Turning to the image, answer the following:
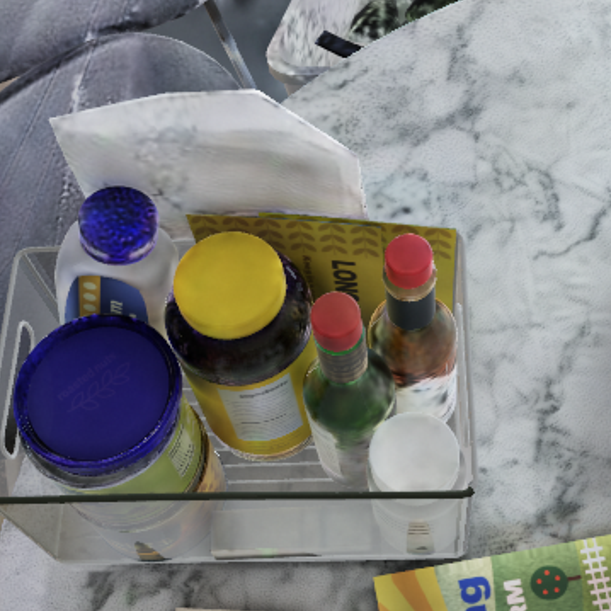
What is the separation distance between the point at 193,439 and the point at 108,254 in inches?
4.55

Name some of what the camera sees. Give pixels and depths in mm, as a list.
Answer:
- blue lid [130,371]: 565 mm

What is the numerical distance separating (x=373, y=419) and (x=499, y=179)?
0.258 m

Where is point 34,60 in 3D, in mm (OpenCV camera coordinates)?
(-313, -283, 1254)

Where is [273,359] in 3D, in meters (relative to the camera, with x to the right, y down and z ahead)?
(-0.016, 0.028, 0.555)

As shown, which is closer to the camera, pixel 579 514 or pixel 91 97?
pixel 579 514

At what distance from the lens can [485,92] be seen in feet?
2.602

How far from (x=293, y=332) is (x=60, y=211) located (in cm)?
66.0

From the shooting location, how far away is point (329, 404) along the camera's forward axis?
562 millimetres

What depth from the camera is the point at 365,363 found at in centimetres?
54.5

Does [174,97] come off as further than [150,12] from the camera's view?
No

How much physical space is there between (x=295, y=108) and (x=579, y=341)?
0.273m

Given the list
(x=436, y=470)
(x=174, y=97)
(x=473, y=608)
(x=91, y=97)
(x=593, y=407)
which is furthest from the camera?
(x=91, y=97)

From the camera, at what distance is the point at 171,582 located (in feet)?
2.121

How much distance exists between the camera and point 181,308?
544 mm

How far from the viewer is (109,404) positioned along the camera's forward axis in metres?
0.558

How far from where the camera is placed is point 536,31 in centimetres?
81.6

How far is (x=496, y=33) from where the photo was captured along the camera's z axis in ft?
2.687
